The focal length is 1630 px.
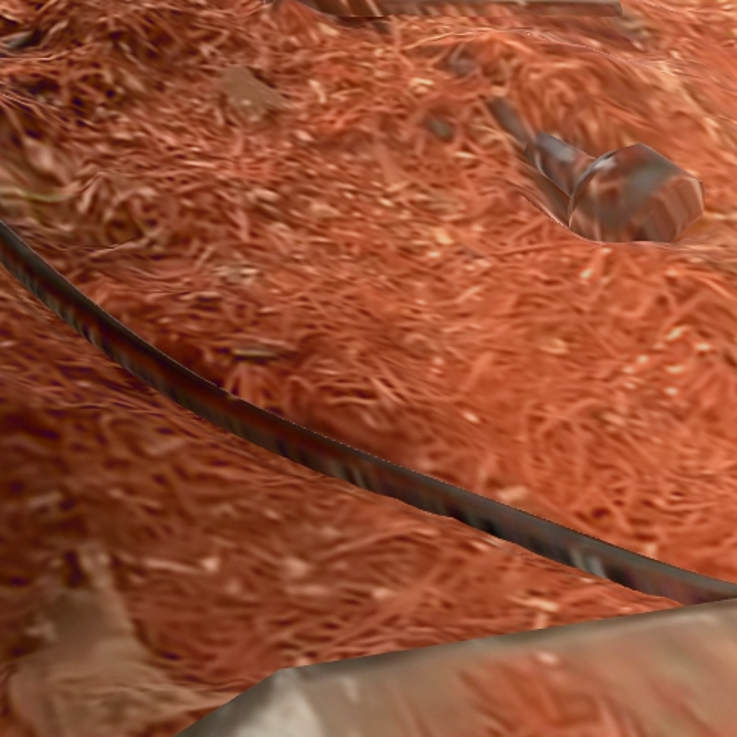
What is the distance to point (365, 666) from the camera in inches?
16.62

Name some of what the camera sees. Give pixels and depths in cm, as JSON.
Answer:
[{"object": "thin curved cable", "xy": [505, 527], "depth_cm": 56.7}]

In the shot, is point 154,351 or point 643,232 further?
point 643,232

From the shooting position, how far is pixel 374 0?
860mm

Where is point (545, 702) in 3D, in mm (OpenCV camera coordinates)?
(46, 87, 425)

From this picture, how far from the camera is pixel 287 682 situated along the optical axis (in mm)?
412

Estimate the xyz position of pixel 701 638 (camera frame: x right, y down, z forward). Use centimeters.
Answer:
(9.3, 7.6, 45.6)

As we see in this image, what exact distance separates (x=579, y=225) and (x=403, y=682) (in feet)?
1.278

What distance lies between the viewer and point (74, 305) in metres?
0.620

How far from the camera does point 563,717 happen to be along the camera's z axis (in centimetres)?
42.2

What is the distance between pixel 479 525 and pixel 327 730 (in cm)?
17.8

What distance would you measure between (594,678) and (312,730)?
0.082 metres

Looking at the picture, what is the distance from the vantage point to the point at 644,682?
43.8cm

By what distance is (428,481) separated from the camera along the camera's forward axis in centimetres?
57.5

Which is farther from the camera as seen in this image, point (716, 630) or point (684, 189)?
point (684, 189)

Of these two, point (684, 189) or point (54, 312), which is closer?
point (54, 312)

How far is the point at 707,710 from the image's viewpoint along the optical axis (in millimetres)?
435

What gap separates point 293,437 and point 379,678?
174mm
